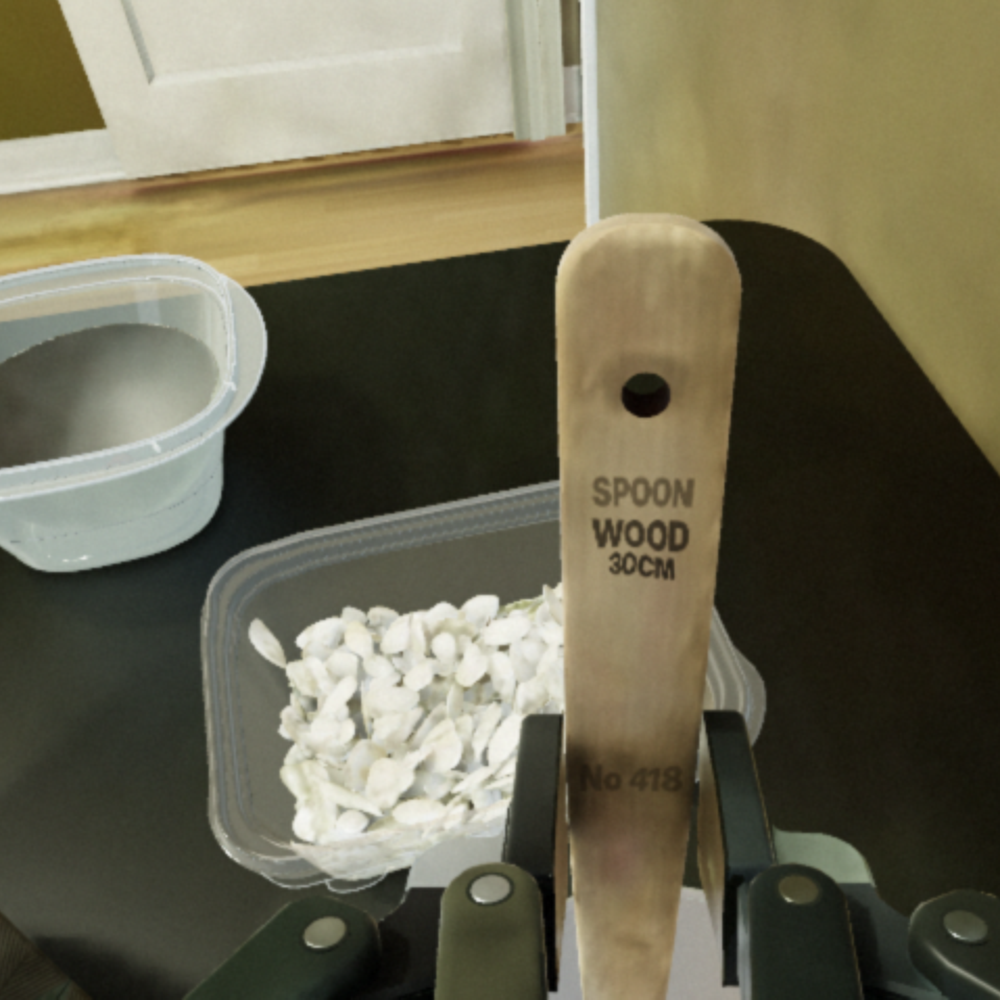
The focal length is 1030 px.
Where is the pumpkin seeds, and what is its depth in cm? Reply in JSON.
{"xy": [474, 712], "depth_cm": 41.2}
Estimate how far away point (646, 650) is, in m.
0.149
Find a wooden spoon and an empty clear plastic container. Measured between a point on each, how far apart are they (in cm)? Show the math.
Wooden spoon: at (621, 744), depth: about 16.0 cm
Empty clear plastic container: at (26, 310), depth: about 51.5 cm
Gap in the image plane: about 32.2 cm
Depth gap = 51.5 - 16.0 = 35.5 cm
Straight-line distance = sqrt(gap in the image plane^2 + depth gap^2) = sqrt(32.2^2 + 35.5^2) = 47.9 cm
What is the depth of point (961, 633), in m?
0.460
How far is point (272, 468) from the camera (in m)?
0.537
